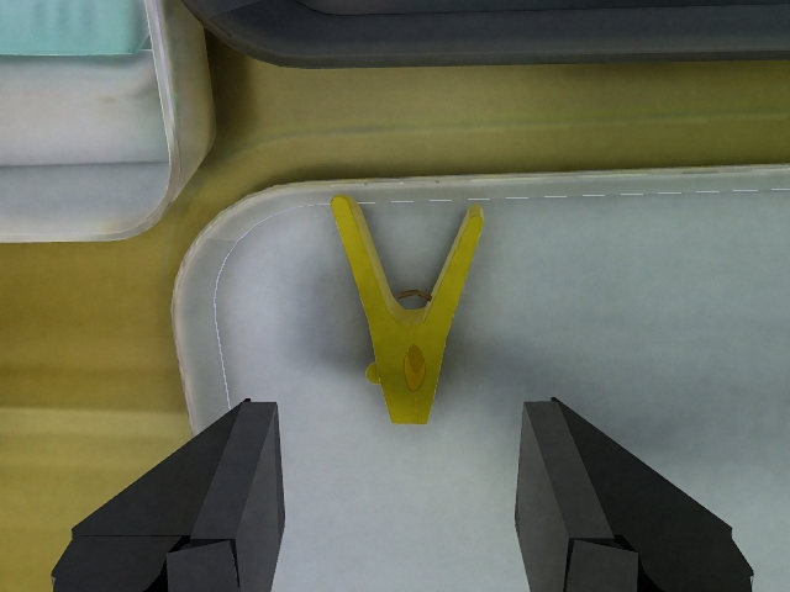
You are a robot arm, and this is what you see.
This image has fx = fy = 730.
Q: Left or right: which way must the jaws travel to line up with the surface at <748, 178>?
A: Right
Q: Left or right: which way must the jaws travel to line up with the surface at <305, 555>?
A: Left
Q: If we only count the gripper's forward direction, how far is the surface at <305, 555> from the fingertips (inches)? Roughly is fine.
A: Roughly 2 in
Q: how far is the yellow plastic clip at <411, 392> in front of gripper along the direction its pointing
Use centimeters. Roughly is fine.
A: Roughly 4 cm
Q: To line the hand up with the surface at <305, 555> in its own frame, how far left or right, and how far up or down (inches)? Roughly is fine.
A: 1 in to the left and 3 in down
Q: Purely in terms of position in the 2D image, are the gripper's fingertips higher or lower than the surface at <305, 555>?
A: Higher
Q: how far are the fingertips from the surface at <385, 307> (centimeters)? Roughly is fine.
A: Roughly 4 cm
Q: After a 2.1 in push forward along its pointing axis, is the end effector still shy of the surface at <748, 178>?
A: No
